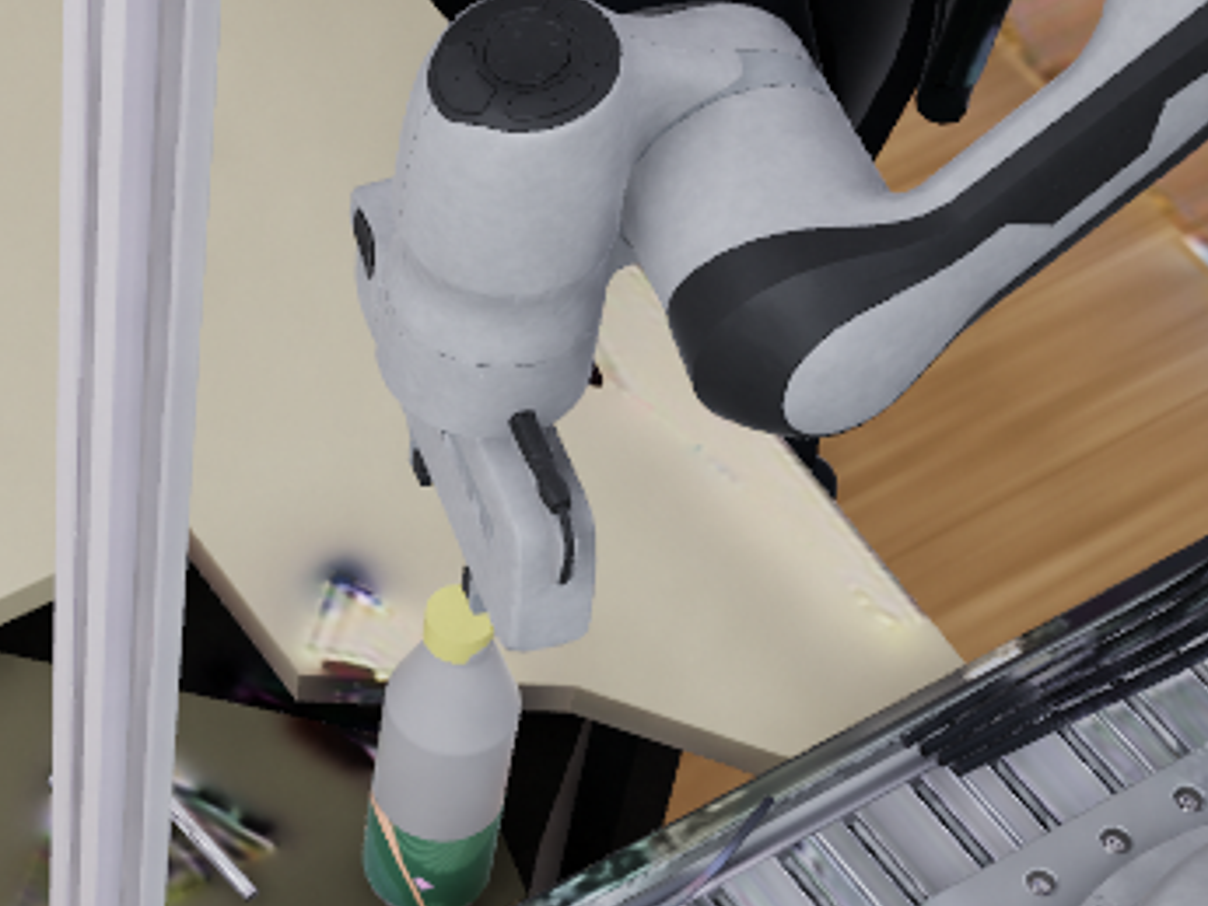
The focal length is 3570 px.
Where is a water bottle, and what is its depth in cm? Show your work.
Position in the image: (435, 872)
Edges: (378, 741), (510, 764)
Span in pixels = √((510 - 378)² + (764 - 741)²) = 134 px
Actual span ≈ 6.2 cm
Depth = focal length · actual span / span in pixels = 3570 · 6.2 / 134 = 165.2 cm
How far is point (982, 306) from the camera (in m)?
1.33
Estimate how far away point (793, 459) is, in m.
1.85
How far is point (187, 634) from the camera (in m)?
1.84
